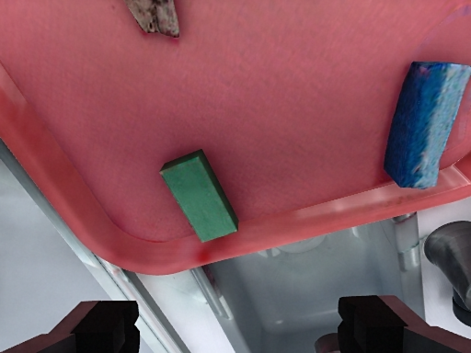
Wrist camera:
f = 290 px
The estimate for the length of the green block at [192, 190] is 63 millimetres.
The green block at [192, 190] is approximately 31 millimetres in width.
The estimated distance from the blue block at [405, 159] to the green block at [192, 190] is 128 millimetres.
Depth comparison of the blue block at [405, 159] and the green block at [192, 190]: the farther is the green block.
